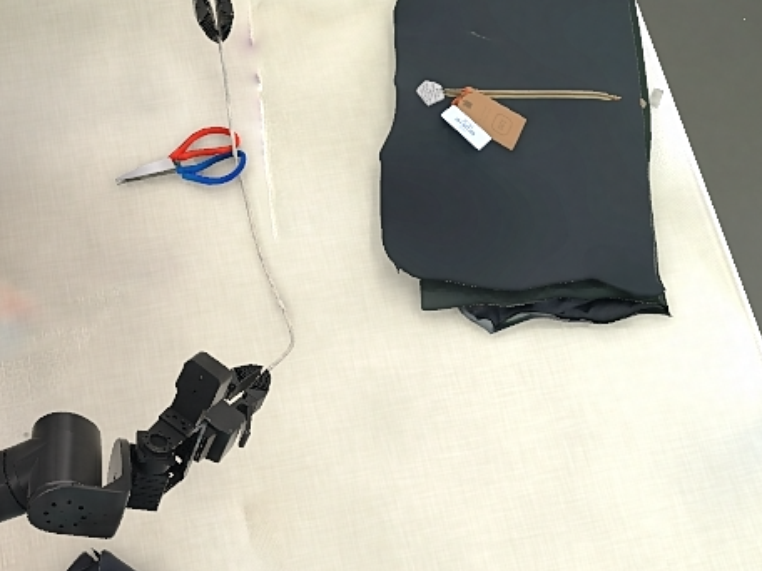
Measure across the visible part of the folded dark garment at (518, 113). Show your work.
True span ≈ 38.9 cm
Endpoints: (396, 107), (643, 121)
Span in pixels = sqrt((643 - 396)^2 + (121 - 107)^2) = 247 px
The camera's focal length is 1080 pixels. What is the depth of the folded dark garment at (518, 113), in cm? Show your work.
Depth = focal length * true span / span in pixels = 1080 * 38.9 / 247 = 170.1 cm
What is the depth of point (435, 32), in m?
1.713
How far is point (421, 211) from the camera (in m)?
1.599
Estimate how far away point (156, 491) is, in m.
1.195
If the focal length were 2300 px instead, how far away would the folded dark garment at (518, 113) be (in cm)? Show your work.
Depth = focal length * true span / span in pixels = 2300 * 38.9 / 247 = 362.2 cm
